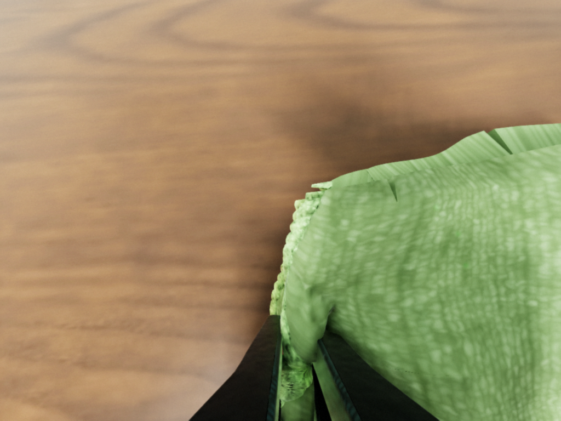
- Pixel (514,303) and pixel (126,35): distance? (in millimetres)
- approx. 269 millimetres
- Pixel (559,121) and pixel (414,137): distance? (in millimetres)
- approx. 82 millimetres
- Pixel (424,168) and pixel (319,33): distance? (in millimetres)
- approx. 151 millimetres
- Pixel (414,137) — depth? (in millimetres)
- approx. 133 millimetres
- How far into the scene is pixel (319,33), counting from the camera? (in millimetres)
- approx. 165 millimetres
- How much distance separates the camera from pixel (514,303)? (in millimetres)
- approx. 51 millimetres
- Say the depth of pixel (42,149). (in millimetres)
- approx. 148 millimetres
